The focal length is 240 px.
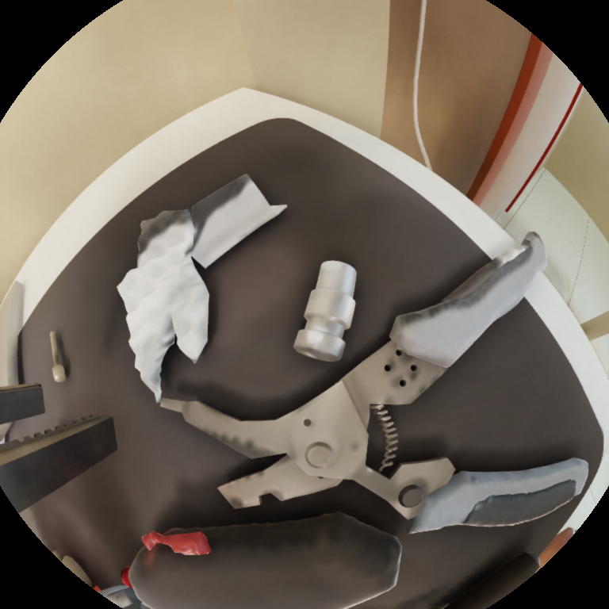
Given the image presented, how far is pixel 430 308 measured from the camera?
0.264ft

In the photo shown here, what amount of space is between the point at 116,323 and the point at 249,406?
0.089m

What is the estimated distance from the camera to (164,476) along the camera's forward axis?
7.6cm

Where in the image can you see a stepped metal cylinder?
[327,310]

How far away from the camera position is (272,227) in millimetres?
114

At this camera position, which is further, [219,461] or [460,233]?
[460,233]

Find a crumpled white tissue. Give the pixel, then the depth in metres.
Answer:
(174,287), 0.094 metres

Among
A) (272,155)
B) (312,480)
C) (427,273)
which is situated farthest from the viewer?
(272,155)

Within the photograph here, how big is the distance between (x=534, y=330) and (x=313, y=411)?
0.111m

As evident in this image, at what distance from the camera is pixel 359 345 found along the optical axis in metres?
0.090

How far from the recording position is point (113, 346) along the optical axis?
101mm

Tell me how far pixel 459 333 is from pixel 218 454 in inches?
3.95

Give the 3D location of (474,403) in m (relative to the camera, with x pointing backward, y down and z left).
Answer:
(-0.076, 0.039, -0.068)

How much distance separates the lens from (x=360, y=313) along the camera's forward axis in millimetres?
94

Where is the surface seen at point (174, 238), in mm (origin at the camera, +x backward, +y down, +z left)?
(-108, -33, 65)

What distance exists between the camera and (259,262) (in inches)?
4.23

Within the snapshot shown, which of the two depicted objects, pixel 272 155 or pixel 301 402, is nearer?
pixel 301 402

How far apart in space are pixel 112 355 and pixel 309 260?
114 mm

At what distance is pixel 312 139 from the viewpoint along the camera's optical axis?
140 millimetres

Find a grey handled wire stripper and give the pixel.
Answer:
(338, 438)
